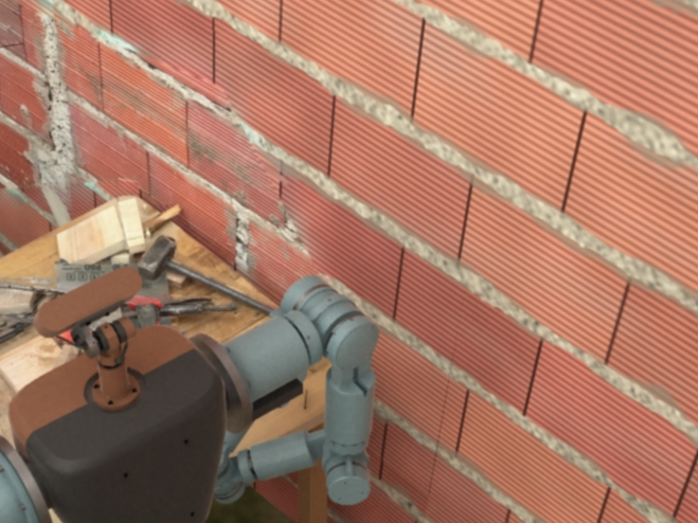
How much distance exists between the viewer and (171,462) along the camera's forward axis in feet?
6.087

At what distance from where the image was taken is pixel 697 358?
80.36 inches

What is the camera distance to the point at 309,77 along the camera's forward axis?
7.887ft

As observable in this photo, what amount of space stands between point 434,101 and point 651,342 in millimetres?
539

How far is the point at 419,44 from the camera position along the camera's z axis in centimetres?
216.5

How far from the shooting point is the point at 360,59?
7.494 feet

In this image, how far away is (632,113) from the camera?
192.0cm

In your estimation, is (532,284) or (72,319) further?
(532,284)

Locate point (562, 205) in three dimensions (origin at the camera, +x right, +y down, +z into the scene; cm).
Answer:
(34.5, -8.9, 209.9)

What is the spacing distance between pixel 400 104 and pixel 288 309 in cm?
43.2

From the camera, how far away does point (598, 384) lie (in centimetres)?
222.4

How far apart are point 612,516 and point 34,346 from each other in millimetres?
1177

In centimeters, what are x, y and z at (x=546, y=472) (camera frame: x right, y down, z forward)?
(37.1, 39.8, 243.0)

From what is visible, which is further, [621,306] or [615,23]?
[621,306]

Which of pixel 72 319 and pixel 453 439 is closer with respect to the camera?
pixel 72 319

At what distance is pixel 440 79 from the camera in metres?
2.168

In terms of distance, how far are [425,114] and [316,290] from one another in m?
0.379
